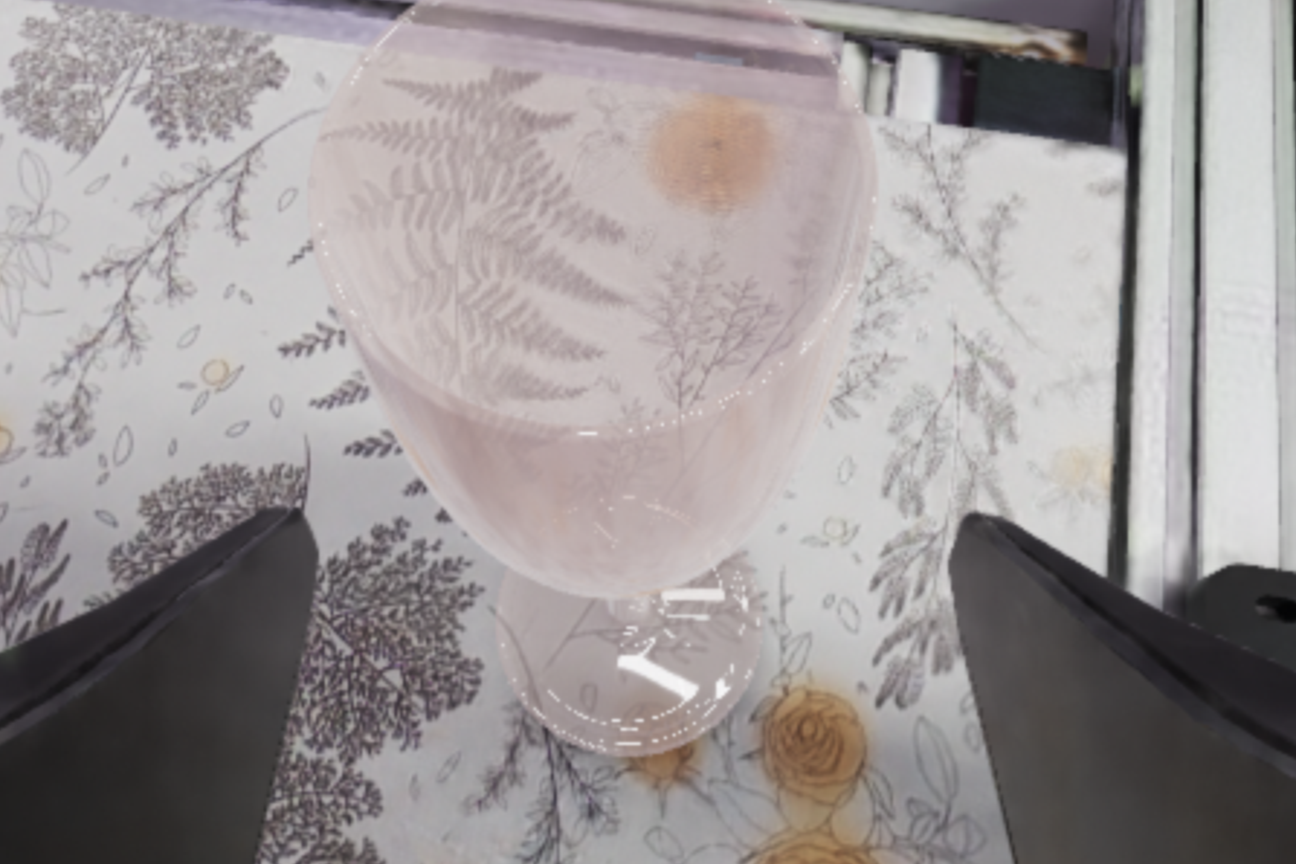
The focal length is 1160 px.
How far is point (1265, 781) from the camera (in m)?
0.08
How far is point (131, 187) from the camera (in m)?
0.35
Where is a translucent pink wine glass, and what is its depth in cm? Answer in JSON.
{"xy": [668, 331], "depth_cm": 18.5}
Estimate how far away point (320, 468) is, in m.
0.32
